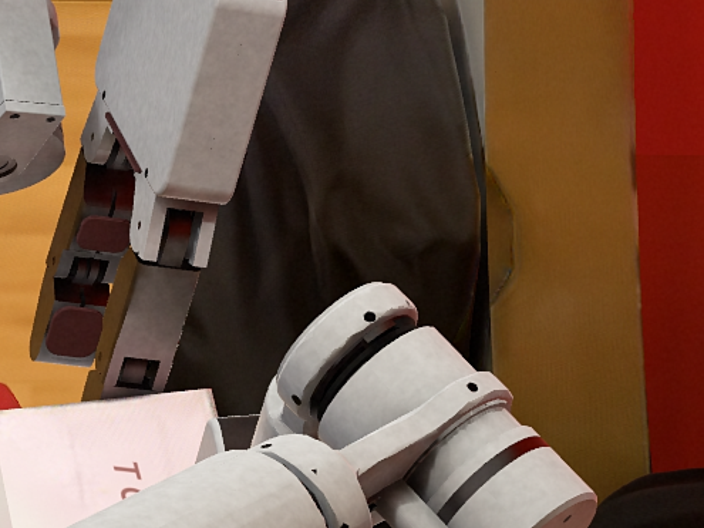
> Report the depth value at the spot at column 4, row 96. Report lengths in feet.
7.6ft
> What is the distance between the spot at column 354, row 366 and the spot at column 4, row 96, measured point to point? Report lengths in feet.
2.0ft
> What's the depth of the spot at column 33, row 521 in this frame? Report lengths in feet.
7.3ft
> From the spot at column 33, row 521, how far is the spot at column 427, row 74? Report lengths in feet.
3.3ft
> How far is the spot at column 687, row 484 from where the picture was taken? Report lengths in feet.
10.1ft
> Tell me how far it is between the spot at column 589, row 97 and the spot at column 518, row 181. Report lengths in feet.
0.3ft
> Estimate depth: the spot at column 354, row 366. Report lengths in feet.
5.7ft
